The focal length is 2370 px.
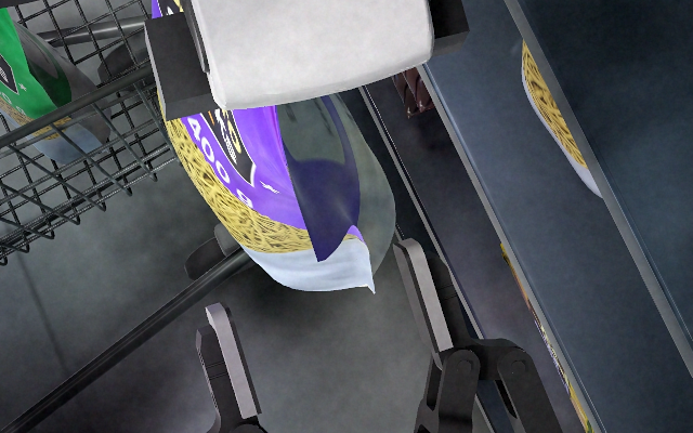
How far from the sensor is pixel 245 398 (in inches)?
31.50

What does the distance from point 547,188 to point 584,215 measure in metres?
0.029

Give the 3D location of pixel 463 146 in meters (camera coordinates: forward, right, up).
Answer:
(1.492, 0.074, 0.044)

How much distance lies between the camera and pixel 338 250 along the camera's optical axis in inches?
39.21

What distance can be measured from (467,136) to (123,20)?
87.5cm

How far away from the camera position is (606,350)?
1.455 metres

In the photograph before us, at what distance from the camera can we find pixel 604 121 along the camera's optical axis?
1094mm

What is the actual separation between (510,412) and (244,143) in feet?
0.465

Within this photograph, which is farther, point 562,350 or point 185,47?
point 562,350

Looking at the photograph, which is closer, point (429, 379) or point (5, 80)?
point (429, 379)

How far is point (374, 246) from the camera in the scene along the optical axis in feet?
3.400

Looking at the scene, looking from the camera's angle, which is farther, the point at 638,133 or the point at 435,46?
the point at 638,133

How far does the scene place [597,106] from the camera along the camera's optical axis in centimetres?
109.6

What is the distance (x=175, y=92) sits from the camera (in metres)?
0.672

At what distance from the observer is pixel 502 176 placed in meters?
1.486

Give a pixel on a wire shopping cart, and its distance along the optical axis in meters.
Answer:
[120, 63], 2.340 meters

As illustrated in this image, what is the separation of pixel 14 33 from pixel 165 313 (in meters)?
0.619

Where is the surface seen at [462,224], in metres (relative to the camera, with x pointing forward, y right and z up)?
(1.878, 0.092, -0.006)
